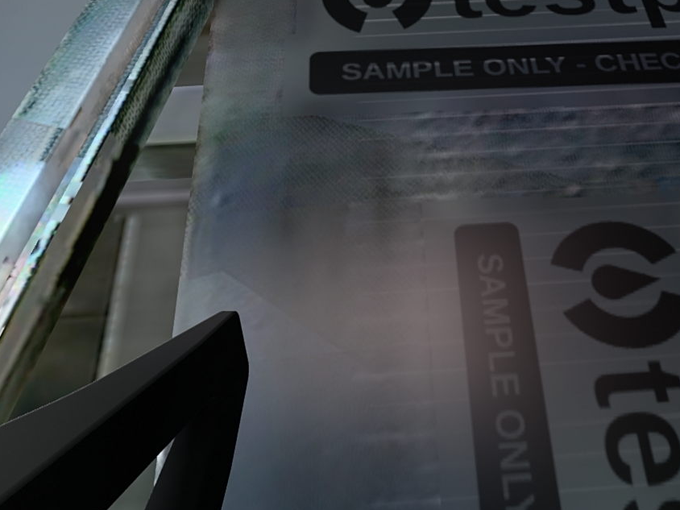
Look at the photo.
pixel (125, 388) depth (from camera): 6 centimeters
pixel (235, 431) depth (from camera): 9 centimeters
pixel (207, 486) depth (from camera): 8 centimeters
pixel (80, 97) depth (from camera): 23 centimeters
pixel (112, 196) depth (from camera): 23 centimeters
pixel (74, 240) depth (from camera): 21 centimeters
